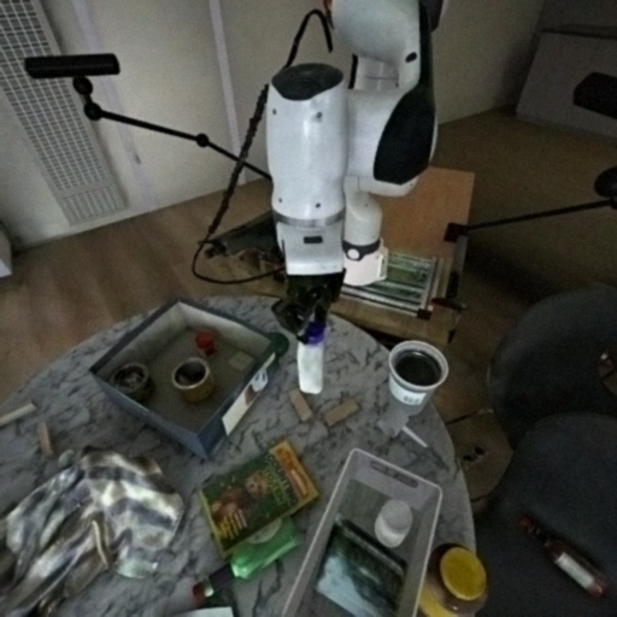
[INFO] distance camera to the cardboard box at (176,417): 79.1 centimeters
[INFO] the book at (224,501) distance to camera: 66.3 centimeters
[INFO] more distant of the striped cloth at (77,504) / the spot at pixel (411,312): the spot at pixel (411,312)
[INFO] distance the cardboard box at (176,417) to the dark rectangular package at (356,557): 46.5 centimeters
